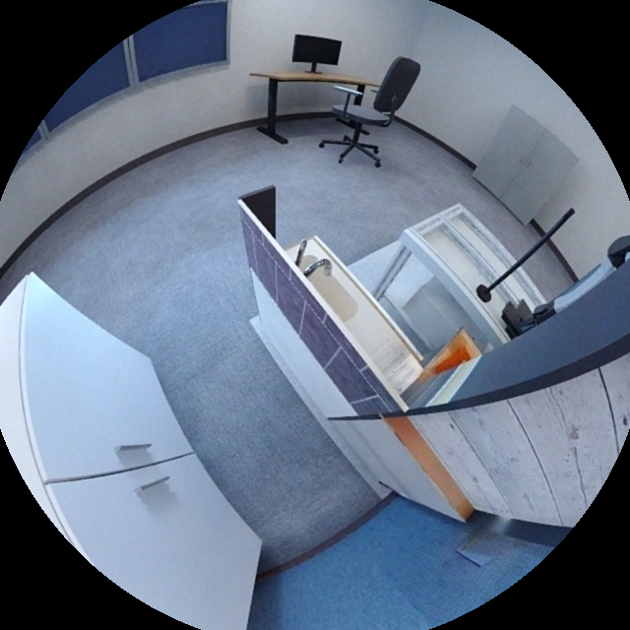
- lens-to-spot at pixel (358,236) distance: 132.9 centimeters
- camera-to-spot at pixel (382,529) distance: 53.9 centimeters
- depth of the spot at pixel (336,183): 157.4 centimeters
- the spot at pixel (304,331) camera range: 48.3 centimeters
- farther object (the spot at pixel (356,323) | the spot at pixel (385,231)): the spot at pixel (385,231)
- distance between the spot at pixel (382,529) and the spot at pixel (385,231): 156.3 centimeters
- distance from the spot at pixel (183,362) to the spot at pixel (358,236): 117.2 centimeters
